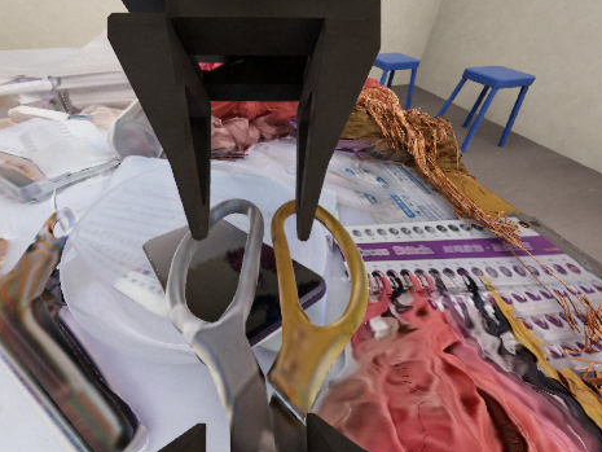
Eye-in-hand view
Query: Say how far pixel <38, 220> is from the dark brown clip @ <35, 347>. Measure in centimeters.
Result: I get 18.3 cm.
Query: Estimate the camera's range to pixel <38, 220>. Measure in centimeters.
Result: 26.0 cm, roughly.
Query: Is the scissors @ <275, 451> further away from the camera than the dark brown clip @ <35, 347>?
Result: No
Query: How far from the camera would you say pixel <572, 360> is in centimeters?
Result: Roughly 21.9 cm from the viewpoint.
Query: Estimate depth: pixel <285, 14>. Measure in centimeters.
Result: Roughly 8.1 cm.
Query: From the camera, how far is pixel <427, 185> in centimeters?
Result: Approximately 37.8 cm.
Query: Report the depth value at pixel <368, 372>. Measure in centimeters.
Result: About 19.0 cm.
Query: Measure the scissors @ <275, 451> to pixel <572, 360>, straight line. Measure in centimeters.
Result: It's about 24.2 cm.
